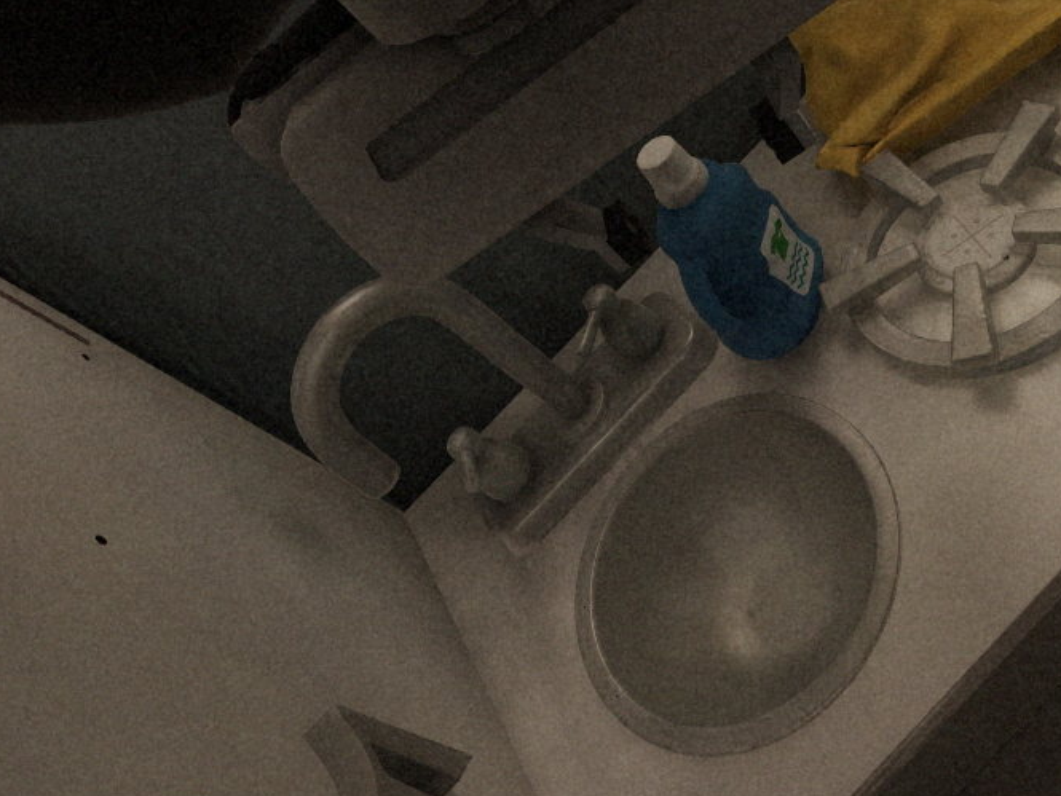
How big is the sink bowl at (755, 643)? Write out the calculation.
Real size ≈ 15.9 cm
Edge pixels: (606, 707), (870, 443)
Size in the image = sqrt((870 - 606)^2 + (707 - 443)^2) = 373 px
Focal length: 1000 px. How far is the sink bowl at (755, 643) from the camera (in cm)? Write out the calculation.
Depth = focal length * real size / size in the image = 1000 * 15.9 / 373 = 42.6 cm
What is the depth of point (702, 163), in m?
0.439
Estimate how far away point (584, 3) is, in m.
0.289
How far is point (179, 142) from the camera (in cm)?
43.6
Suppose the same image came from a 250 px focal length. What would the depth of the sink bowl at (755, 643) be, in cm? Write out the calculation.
Depth = focal length * real size / size in the image = 250 * 15.9 / 373 = 10.7 cm
